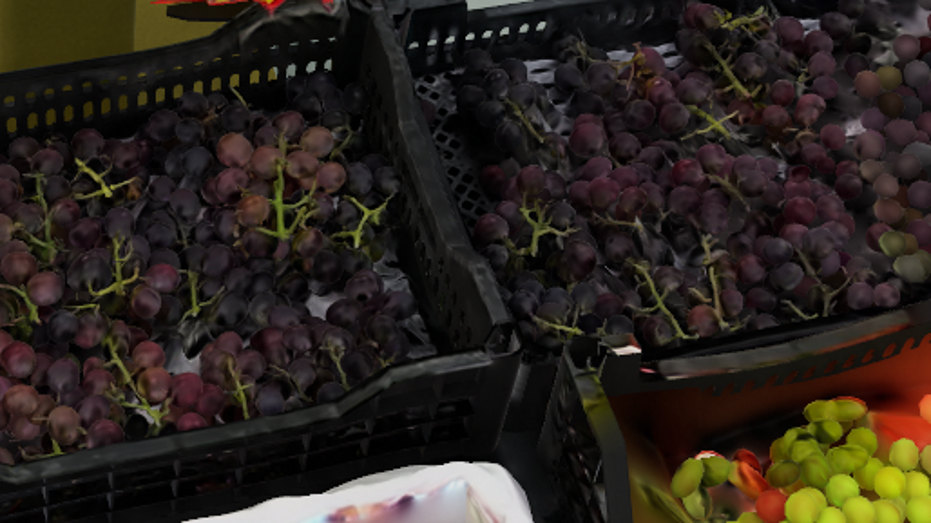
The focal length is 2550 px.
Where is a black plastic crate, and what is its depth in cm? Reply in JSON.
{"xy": [104, 480], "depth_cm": 192.5}
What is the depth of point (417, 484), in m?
1.862
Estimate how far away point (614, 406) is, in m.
1.955
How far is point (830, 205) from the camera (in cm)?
209.8
